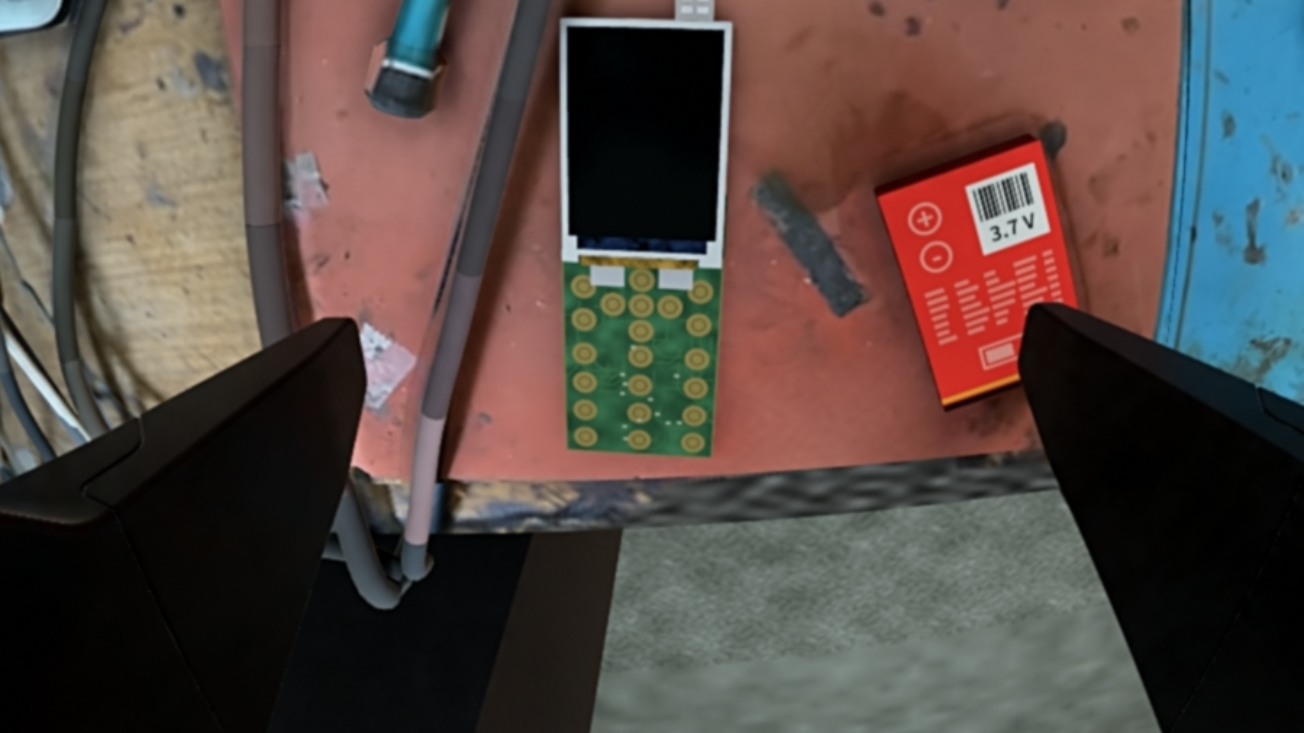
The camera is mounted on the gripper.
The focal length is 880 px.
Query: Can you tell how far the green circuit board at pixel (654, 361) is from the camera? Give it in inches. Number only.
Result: 7.3
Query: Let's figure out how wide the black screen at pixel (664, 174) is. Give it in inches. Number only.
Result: 1.3
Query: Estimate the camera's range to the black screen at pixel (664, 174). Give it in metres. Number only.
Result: 0.168
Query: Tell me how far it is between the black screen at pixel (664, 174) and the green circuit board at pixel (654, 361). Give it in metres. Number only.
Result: 0.042
